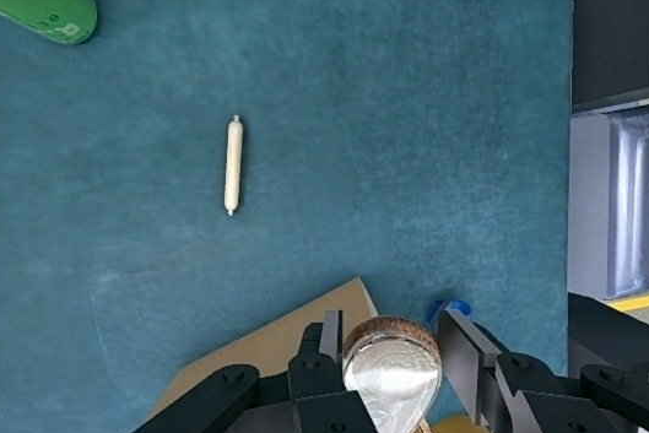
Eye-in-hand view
Measured against the claw, the cream rod near [236, 147] lies left.
For the fingertips to be even with the cream rod near [236, 147], the arm must advance 8.1 in.
